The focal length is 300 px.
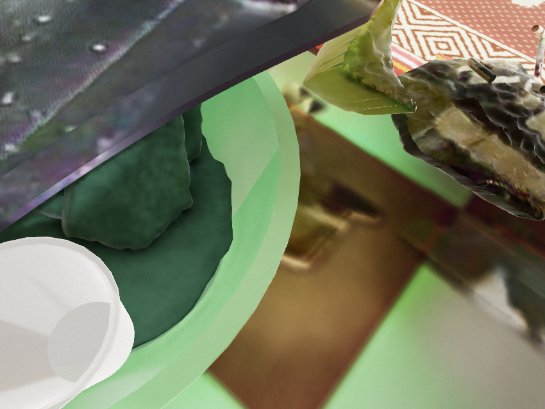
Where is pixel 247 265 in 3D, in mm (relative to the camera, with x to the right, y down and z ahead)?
(-16, 39, 180)

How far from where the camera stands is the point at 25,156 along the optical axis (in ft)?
0.474

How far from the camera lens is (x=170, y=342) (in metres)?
0.194

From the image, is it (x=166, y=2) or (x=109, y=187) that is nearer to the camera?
(x=166, y=2)

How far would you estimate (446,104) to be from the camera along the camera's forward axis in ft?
0.852

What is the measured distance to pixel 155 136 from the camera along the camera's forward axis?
0.600ft

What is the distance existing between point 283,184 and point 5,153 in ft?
0.466

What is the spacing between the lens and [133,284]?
21.9cm

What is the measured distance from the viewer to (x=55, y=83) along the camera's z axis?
153mm

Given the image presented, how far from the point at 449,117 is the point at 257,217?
0.173m

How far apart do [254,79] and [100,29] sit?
0.111m

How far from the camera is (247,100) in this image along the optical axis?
10.19 inches

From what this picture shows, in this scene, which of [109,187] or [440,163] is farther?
[440,163]

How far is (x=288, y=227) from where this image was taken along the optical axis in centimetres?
18.4

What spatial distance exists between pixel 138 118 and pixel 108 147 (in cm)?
1.7

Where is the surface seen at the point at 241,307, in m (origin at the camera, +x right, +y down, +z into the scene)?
(-0.017, 0.057, 0.157)

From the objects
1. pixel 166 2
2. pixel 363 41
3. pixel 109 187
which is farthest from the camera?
pixel 363 41
